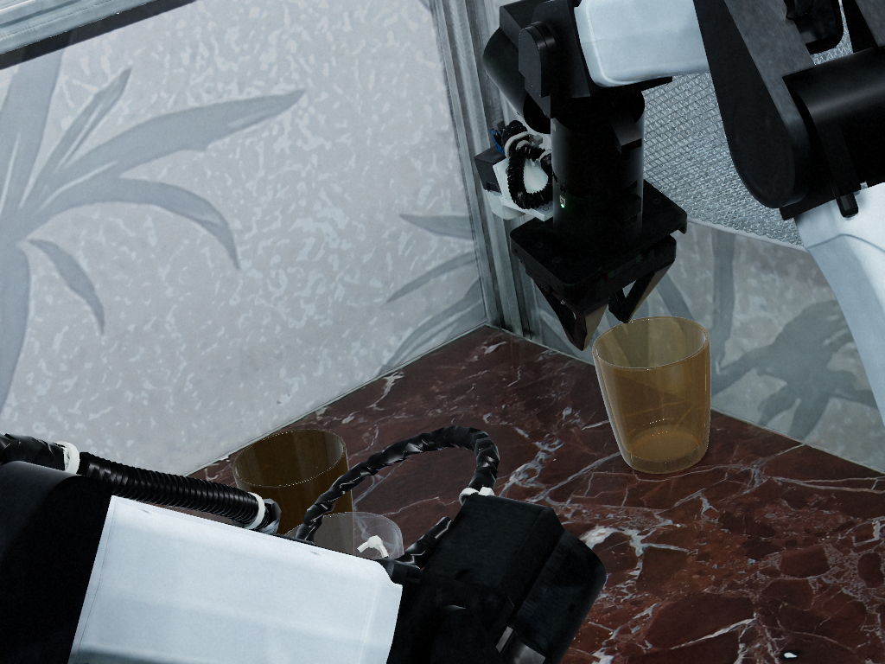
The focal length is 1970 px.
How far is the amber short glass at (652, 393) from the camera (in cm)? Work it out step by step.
Real size: about 11.5 cm
Edge pixels: (649, 316), (656, 473)
Apparent size = sqrt((656 - 649)^2 + (473 - 316)^2) = 157 px
Depth = focal length * real size / apparent size = 1970 * 11.5 / 157 = 144.3 cm
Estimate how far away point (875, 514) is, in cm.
131.7
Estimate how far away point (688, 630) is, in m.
1.232
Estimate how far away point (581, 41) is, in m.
1.132
